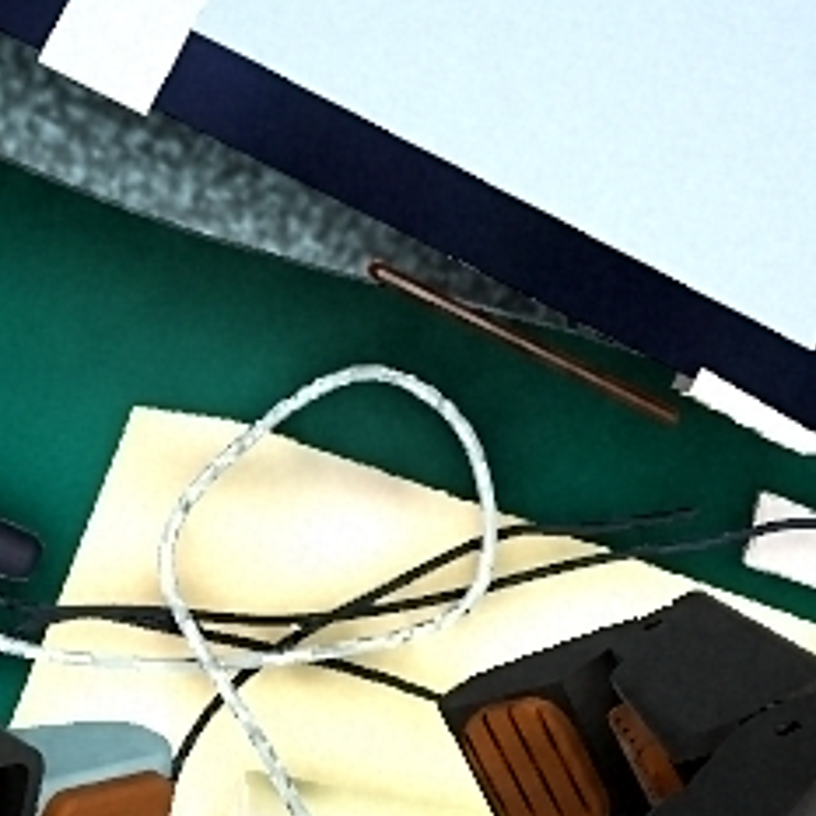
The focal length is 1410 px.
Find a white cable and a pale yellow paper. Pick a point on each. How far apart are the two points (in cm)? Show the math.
White cable: pixel (187, 625), depth ≈ 29.3 cm
Pale yellow paper: pixel (274, 527), depth ≈ 30.5 cm
Offset in the image plane ≈ 2.6 cm
Depth offset = 30.5 − 29.3 = 1.2 cm
Distance = √(offset in the image plane² + depth offset²) = √(2.6² + 1.2²) = 2.9 cm
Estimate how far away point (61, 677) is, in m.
0.306
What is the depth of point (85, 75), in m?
0.220
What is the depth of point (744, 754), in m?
0.113
